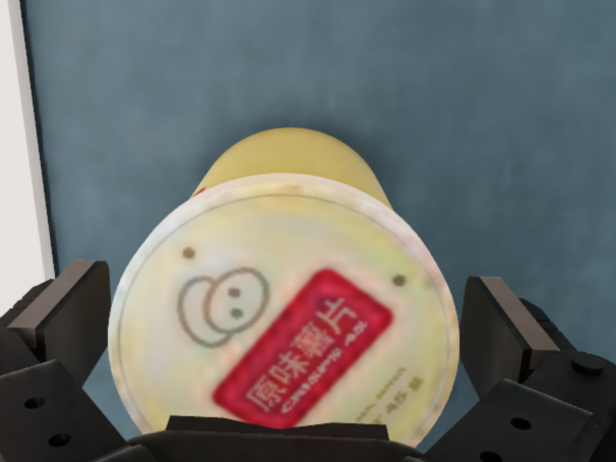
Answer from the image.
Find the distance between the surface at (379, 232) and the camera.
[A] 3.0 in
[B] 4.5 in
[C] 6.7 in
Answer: [B]
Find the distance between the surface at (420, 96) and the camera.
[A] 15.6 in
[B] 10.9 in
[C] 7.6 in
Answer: [C]
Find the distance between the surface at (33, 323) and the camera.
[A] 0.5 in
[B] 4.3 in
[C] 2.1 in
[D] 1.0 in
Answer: [B]
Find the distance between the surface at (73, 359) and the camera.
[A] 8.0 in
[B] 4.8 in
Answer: [B]
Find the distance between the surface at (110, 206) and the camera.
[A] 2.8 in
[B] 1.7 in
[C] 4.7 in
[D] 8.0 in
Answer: [D]
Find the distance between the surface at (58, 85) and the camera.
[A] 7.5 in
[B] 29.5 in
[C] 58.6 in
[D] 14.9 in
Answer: [A]
